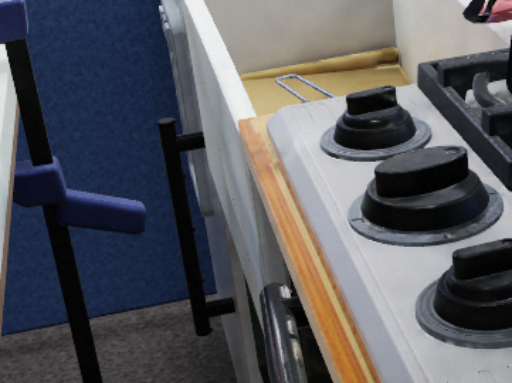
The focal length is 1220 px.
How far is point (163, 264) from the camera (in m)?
1.460
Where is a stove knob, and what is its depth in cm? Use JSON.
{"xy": [484, 280], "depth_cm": 38.5}
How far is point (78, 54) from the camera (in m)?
1.337
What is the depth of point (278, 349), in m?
0.515
